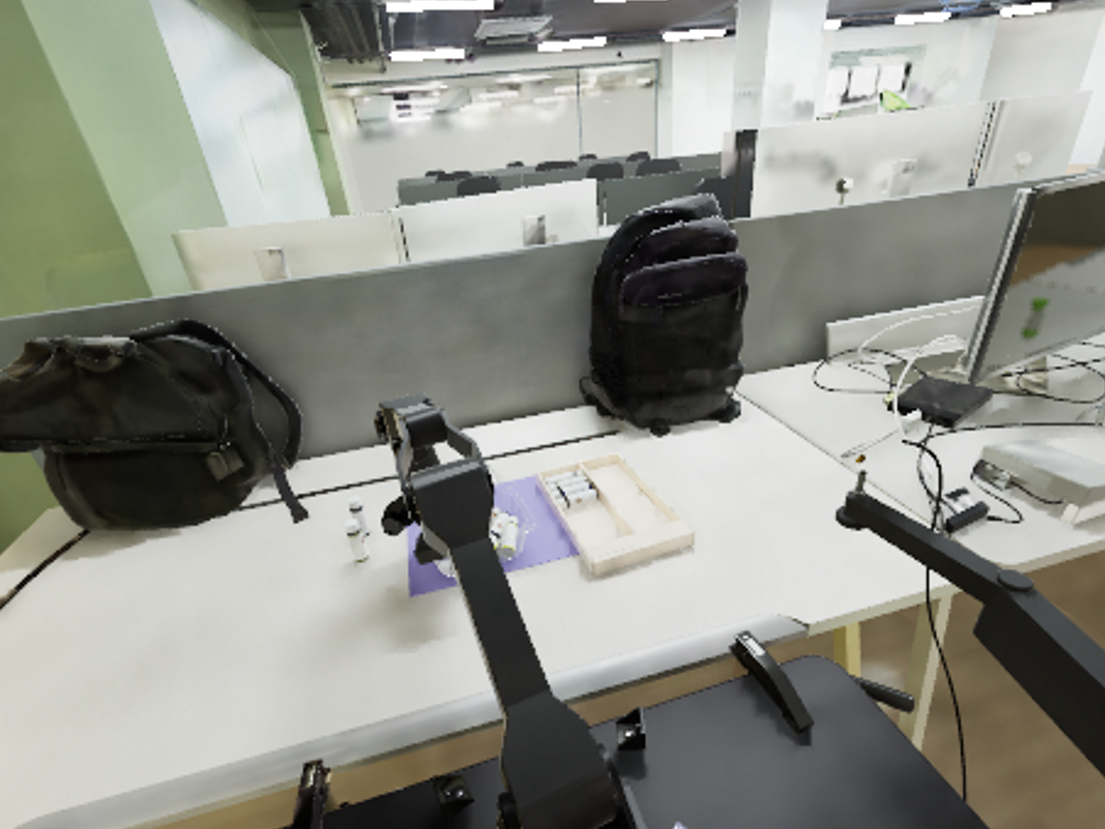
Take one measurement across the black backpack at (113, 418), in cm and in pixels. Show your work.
Real size ≈ 36.6 cm
Endpoints: (88, 337), (147, 530)
Size in pixels = sqrt((147 - 88)^2 + (530 - 337)^2) = 202 px
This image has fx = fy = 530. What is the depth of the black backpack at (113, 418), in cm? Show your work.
Depth = focal length * real size / size in pixels = 530 * 36.6 / 202 = 96.0 cm
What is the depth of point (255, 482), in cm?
114.2
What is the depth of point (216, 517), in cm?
105.0
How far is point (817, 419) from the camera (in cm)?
118.8
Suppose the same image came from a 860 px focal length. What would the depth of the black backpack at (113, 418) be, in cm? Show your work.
Depth = focal length * real size / size in pixels = 860 * 36.6 / 202 = 155.8 cm
